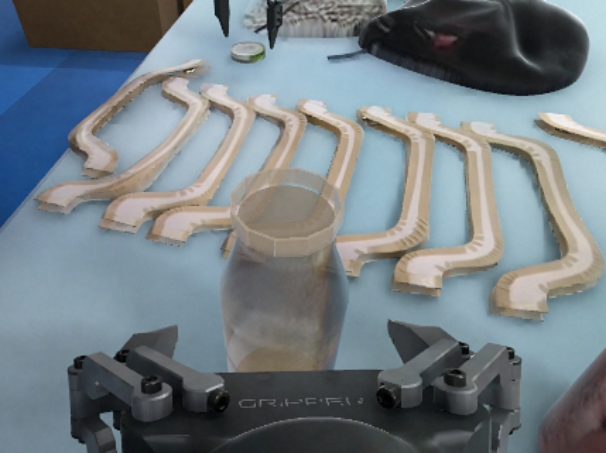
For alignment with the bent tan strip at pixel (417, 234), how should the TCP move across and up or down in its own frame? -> Right by 12.3 centimeters / up by 2.6 centimeters.
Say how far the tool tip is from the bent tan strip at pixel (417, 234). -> 19.5 centimeters.
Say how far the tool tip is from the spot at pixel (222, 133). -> 33.0 centimeters.
